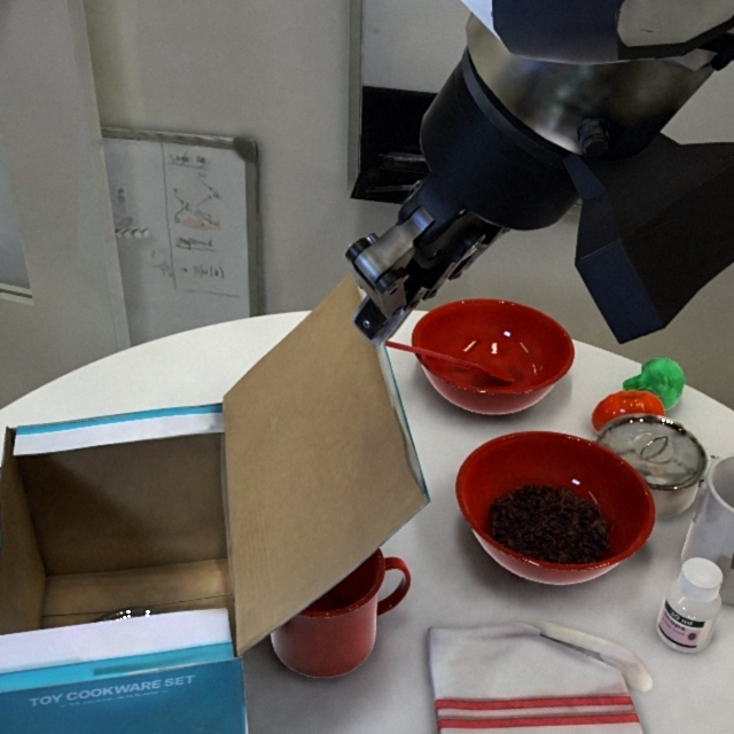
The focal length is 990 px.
The distance between the lens and the red bowl seen at (599, 474) is 86.6 cm.
The distance between the lens and the small white bottle seen at (680, 625) is 74.5 cm.
The distance between the lens and the spot at pixel (203, 588) is 79.8 cm.
The distance between the lens and the spot at pixel (296, 574) is 55.6 cm.
The distance between the lens and the spot at pixel (98, 344) is 182.5 cm.
The distance between the lens and the spot at pixel (190, 678) is 55.7 cm.
In this image, the depth of the spot at pixel (103, 268) is roughly 171.5 cm.
